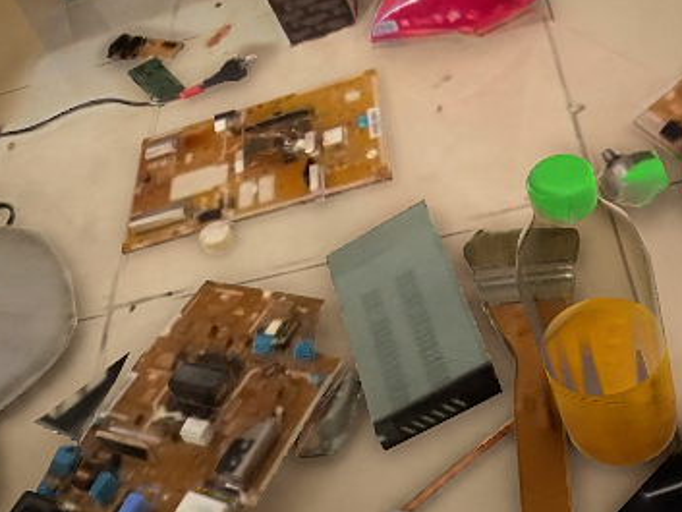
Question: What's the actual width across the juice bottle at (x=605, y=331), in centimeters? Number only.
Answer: 6.4

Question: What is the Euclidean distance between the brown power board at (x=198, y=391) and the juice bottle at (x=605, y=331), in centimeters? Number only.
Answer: 28.6

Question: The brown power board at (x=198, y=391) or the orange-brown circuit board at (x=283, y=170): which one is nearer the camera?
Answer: brown power board

